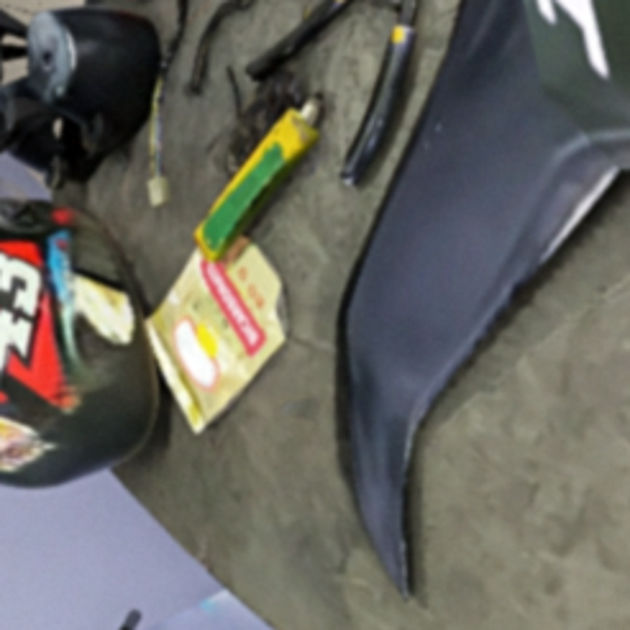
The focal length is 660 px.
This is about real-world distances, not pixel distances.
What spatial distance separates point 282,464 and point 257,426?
0.115 ft

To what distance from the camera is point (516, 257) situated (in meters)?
0.305

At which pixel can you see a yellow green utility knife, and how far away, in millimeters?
(229, 208), 452 millimeters

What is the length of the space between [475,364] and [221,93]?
272 millimetres

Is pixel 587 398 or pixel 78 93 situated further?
pixel 78 93

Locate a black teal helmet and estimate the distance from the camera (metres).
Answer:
(16, 377), 0.437 metres

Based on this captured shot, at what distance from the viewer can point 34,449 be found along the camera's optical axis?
0.451 m

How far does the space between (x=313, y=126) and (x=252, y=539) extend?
0.334m

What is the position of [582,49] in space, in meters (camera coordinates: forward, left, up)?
(0.244, -0.112, 0.110)

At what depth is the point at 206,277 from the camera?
0.500 m

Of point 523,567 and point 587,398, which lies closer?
point 587,398

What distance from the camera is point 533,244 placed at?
29.5 cm

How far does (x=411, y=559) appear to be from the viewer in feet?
1.379

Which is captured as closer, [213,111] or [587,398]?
[587,398]

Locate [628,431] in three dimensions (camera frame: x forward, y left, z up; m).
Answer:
(0.308, -0.157, -0.065)

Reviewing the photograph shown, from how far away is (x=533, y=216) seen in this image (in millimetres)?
289

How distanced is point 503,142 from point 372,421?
19.9 cm

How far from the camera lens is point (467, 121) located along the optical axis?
0.984 ft

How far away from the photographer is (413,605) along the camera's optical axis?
1.401 feet
